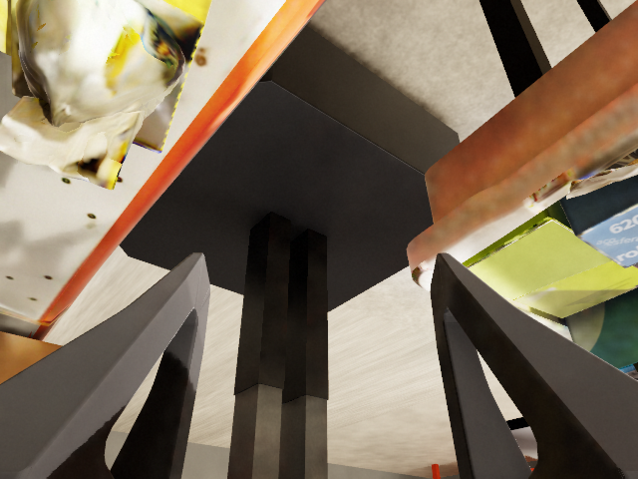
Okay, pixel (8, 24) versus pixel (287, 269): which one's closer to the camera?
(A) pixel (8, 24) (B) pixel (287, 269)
(A)
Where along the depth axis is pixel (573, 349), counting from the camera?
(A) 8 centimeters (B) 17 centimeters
(A)
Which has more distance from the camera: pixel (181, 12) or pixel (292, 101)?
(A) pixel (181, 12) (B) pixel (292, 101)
(B)
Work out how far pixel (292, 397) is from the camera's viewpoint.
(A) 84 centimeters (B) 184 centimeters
(A)
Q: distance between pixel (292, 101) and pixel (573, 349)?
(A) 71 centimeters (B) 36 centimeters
(A)
